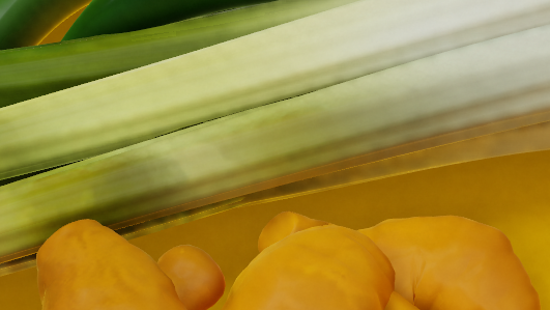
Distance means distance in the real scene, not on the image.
[INFO] d(the spot at pixel (324, 95), the spot at pixel (340, 25)): 0.6 inches
[INFO] the spot at pixel (17, 218) camera range: 7.8 inches
[INFO] the spot at pixel (290, 133) distance from lens: 7.9 inches
